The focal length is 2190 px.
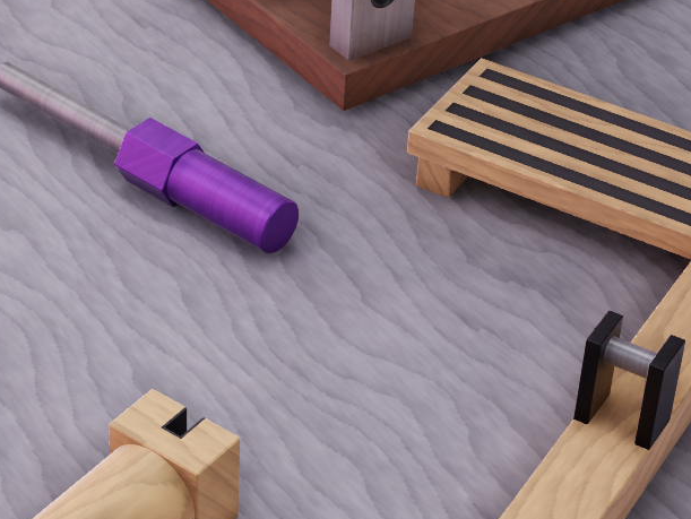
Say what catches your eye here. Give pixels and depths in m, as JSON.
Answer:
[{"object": "treadle", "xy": [535, 126], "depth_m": 0.465}, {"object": "wooden cylinder", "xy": [156, 503], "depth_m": 0.372}, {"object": "pin", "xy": [161, 147], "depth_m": 0.456}]

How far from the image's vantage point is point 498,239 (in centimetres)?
45.9

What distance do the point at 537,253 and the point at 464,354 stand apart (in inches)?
1.43

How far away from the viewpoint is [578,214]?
45.0 centimetres

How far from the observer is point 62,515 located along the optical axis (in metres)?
0.365

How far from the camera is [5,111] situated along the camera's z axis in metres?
0.486

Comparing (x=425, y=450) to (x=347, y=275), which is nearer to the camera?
(x=425, y=450)

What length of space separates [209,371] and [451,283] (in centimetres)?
5.6

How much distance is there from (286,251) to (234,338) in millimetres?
29

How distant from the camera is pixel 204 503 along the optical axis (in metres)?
0.379

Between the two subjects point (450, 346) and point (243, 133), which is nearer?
point (450, 346)

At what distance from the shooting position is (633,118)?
0.470 metres

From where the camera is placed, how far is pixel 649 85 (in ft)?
1.661

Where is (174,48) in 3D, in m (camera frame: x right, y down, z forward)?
(-0.040, -0.049, 0.509)

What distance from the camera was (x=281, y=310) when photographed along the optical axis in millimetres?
438

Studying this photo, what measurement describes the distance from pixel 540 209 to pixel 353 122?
0.049m

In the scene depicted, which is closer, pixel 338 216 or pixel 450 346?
pixel 450 346

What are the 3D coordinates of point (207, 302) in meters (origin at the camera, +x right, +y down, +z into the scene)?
(-0.028, 0.009, 0.439)
